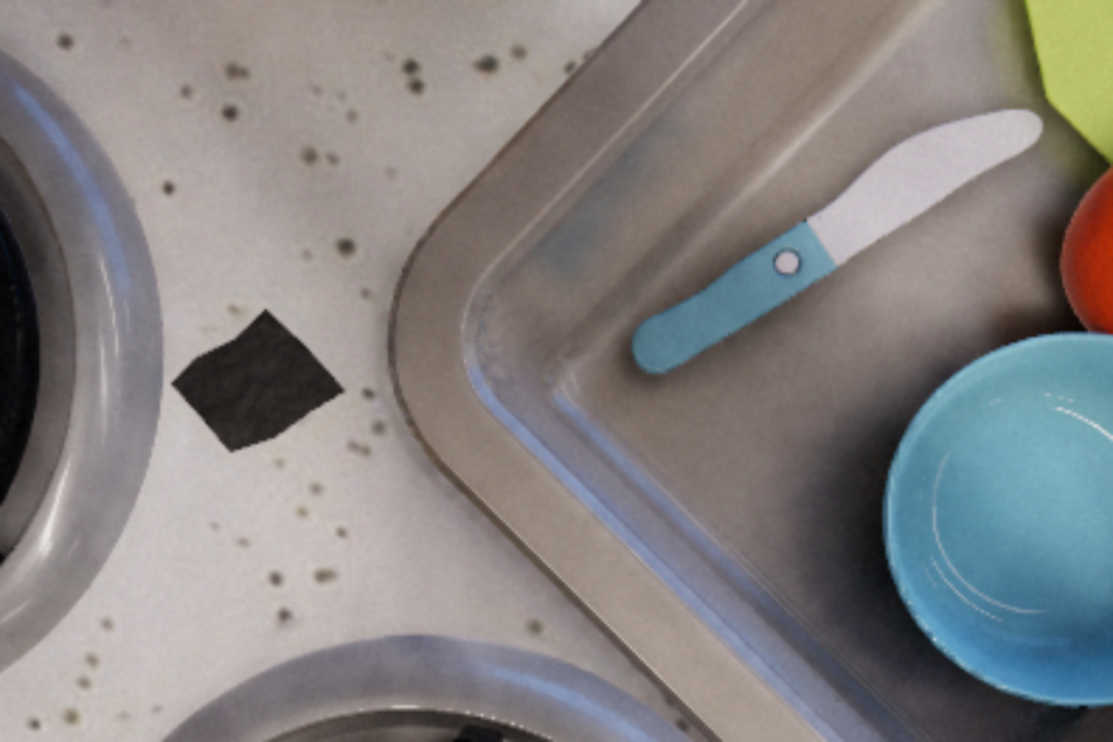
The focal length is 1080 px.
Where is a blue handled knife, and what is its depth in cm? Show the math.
Position in the image: (883, 209)
Edge pixels: (632, 355), (1021, 109)
Span in pixels = √((1021 − 632)² + (355 − 109)²) = 460 px
Actual span ≈ 10.6 cm
Depth = focal length × actual span ÷ span in pixels = 1080 × 10.6 ÷ 460 = 24.9 cm
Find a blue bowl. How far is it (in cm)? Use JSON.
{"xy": [1072, 507], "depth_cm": 25.0}
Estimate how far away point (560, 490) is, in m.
0.19
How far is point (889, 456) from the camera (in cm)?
26.0
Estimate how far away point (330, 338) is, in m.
0.20
